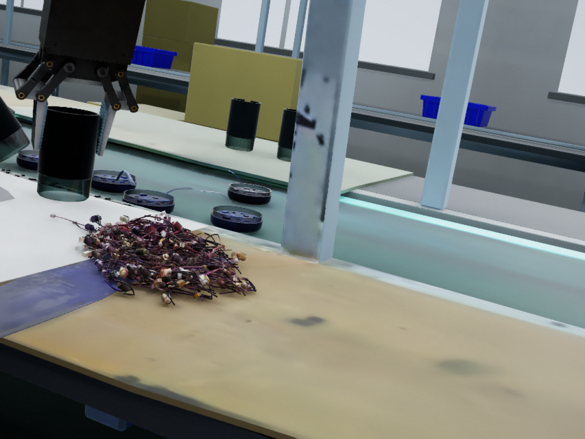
pixel column 211, row 327 to the grey metal post at column 308, row 166 straight line: 26.4 centimetres.
point-to-point distance pixel column 121, row 240–pixel column 397, row 372: 32.5 centimetres.
depth reading for the grey metal post at column 308, row 166: 75.6 centimetres.
pixel column 397, row 372 camera range: 51.3 centimetres.
lens-to-pixel column 234, row 290 distance: 61.5 centimetres.
nearest pick (pixel column 313, row 223, pixel column 211, row 327): Pixel column 211, row 327.
pixel column 121, row 240 depth value: 71.7 centimetres.
camera distance difference pixel column 73, row 214 vs pixel column 106, row 388: 35.0 centimetres.
